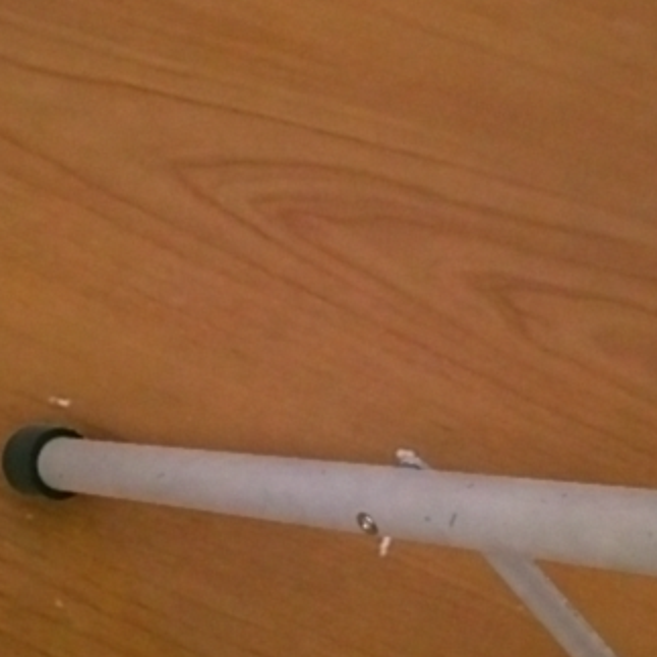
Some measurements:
37 cm — is the spot at (159, 62) closer than that to the camera?
no
What's the straight distance from the spot at (556, 289) over to the spot at (159, 62)? [centimeters]
The distance is about 14.4 cm.
Estimate depth: the spot at (637, 381). [centimeters]
That's 46.7 cm.
How much distance separates the camera from the spot at (373, 271)? [centimeters]
I'd estimate 48.6 cm.
Distance between the spot at (373, 271) and the spot at (232, 153) please
[centimeters]
Close to 6.0 cm.
